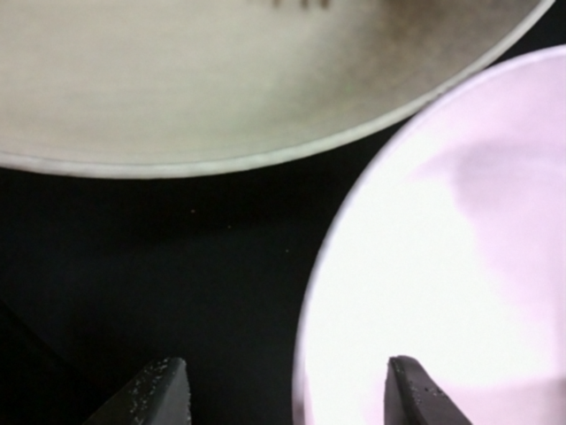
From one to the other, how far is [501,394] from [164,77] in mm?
113

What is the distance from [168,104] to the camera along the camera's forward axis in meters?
0.124

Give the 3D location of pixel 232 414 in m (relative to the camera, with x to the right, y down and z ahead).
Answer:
(-0.012, 0.049, 0.138)

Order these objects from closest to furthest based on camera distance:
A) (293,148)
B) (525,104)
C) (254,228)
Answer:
(293,148) < (525,104) < (254,228)

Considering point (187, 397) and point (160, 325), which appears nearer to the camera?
point (187, 397)

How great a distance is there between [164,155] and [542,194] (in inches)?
3.90

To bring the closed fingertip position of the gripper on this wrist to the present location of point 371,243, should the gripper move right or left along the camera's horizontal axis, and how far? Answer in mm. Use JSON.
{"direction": "right", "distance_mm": 21}

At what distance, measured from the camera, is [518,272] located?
0.145 metres

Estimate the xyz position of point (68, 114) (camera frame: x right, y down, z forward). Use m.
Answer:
(-0.044, -0.020, 0.116)

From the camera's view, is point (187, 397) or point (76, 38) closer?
point (187, 397)

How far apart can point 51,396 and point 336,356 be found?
0.216 feet

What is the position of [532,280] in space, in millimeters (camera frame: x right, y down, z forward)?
(64, 17, 145)

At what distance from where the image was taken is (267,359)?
5.50 inches

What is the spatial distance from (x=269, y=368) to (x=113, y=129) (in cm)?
6.8

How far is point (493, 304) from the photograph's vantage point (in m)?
0.144

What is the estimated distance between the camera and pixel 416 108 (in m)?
0.097

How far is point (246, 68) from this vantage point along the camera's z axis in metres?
0.132

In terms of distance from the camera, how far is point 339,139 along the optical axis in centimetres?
9.3

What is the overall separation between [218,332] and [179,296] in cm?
1.3

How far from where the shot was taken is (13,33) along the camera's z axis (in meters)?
0.123

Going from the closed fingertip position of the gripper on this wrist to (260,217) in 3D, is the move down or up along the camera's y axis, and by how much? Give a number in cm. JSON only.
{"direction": "up", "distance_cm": 2.8}

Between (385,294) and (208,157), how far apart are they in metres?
0.066

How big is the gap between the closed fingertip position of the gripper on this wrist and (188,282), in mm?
52

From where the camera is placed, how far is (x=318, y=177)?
0.468 ft

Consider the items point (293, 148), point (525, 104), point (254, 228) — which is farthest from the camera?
point (254, 228)

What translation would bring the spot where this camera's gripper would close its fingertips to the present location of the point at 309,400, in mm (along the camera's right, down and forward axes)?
(4, 4, 7)
